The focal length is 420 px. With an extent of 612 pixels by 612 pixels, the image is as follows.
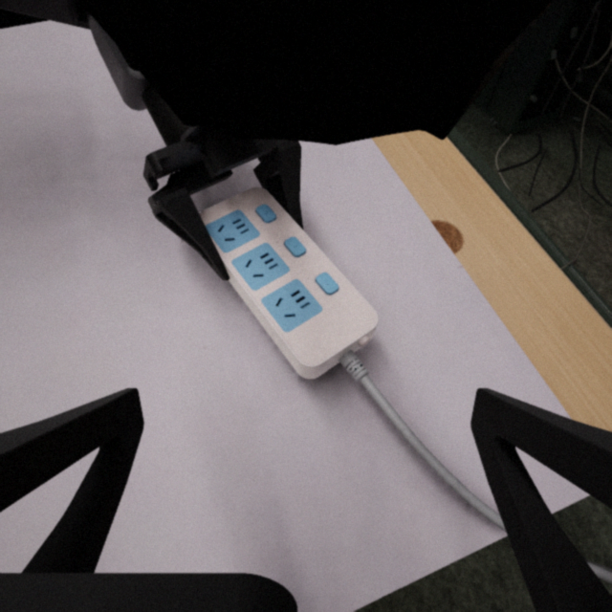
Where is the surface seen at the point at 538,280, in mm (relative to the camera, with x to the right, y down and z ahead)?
(224, -24, 399)

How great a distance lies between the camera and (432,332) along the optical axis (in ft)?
1.145

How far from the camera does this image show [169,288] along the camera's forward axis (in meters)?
0.371

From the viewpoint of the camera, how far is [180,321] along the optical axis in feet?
1.159

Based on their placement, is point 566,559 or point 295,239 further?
point 295,239

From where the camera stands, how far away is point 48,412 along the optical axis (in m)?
0.313

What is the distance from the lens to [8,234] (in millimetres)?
401

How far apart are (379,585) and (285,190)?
28.3 centimetres

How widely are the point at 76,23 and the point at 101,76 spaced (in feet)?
0.801

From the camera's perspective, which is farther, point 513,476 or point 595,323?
point 595,323

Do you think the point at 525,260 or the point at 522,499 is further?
the point at 525,260

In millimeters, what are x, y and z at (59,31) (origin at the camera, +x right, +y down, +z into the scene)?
(-351, -392, 593)

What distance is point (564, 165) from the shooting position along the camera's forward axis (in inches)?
54.79

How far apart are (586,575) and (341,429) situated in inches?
8.75

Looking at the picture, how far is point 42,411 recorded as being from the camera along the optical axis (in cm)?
31.4

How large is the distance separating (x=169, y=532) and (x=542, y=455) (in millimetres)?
259

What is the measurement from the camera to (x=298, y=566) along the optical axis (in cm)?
26.4

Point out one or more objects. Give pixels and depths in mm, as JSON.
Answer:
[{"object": "grey power cord", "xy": [480, 508], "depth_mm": 268}, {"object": "white power strip", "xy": [302, 322], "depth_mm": 296}]
